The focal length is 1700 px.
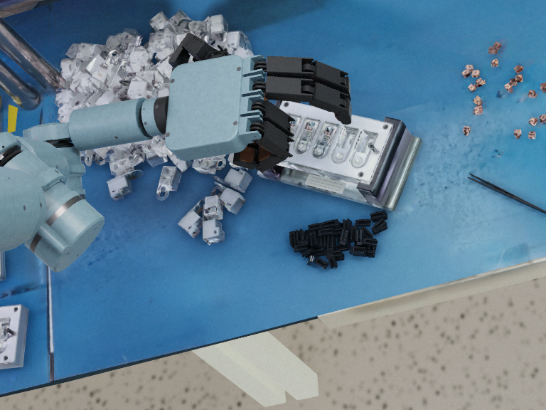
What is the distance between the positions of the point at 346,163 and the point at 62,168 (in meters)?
0.33

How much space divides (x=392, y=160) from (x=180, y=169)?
29.3 centimetres

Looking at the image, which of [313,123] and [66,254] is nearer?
[66,254]

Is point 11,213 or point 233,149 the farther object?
point 233,149

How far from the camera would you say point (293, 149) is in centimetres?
201.0

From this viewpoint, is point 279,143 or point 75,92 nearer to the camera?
point 279,143

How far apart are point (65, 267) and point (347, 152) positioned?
416mm

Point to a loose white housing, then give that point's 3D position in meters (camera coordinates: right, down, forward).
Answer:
[215,205], at (-0.069, 0.000, 2.061)

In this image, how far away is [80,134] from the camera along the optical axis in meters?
1.92

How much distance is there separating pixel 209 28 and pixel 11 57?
25.4 cm

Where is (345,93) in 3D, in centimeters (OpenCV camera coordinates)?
(8.0, -12.3, 187.9)

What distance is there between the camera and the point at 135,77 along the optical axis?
212.7 centimetres

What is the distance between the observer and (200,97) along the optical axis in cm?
186.8

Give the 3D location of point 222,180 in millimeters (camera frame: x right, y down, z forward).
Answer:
(-62, -30, 2082)

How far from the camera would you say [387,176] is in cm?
197.2

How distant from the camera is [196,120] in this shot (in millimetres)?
1857

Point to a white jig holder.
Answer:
[396,165]

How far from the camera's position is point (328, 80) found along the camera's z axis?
6.136 feet

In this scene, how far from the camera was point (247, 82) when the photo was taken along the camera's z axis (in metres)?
1.85
